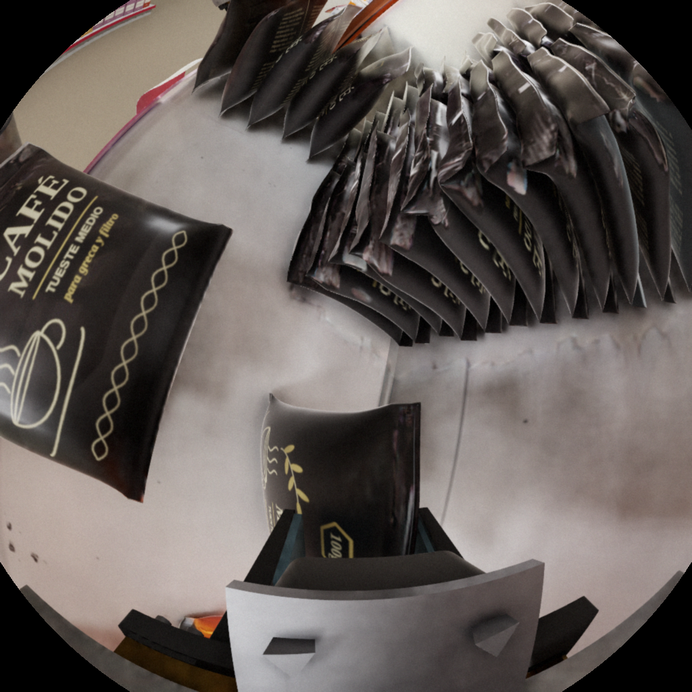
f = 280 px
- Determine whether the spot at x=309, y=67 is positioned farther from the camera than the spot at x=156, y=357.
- yes
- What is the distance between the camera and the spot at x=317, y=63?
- 5.5 in
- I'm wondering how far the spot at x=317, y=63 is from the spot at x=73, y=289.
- 9.0 in
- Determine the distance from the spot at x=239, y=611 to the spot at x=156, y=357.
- 3.4 in
